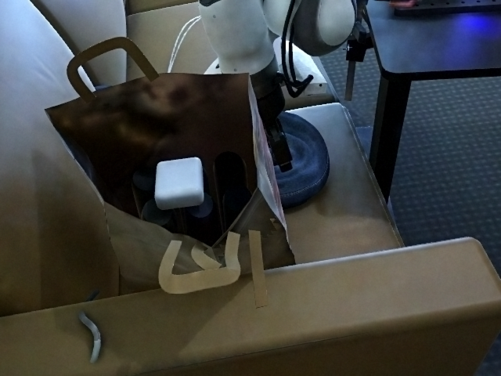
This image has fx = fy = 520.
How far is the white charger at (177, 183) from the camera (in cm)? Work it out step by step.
Actual span ≈ 6.1 cm
Opposite edges: (155, 186), (203, 180)
Span in pixels = √((203 - 155)² + (186 - 180)²) = 48 px
Depth = focal length × actual span / span in pixels = 520 × 6.1 / 48 = 66.1 cm
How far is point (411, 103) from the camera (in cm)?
184.6
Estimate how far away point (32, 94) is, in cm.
76.4
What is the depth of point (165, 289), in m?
0.41
